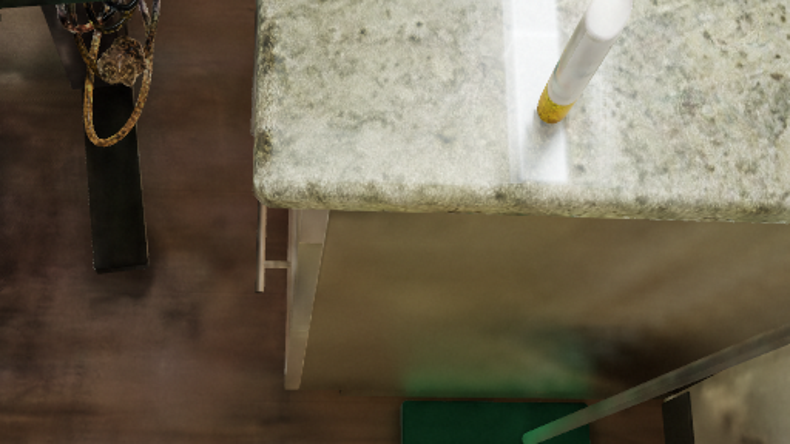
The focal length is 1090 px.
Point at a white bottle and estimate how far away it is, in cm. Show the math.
Pixel: (611, 19)
Endpoints: (570, 38), (604, 58)
Apparent size = sqrt((604 - 570)**2 + (58 - 38)**2) = 39 px
Actual size ~ 2.3 cm
Depth = focal length * actual size / apparent size = 1090 * 2.3 / 39 = 64.3 cm
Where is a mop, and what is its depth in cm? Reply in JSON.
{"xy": [519, 426], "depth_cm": 146.7}
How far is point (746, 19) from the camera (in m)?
0.75
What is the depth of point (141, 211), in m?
1.46
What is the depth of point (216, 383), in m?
1.47
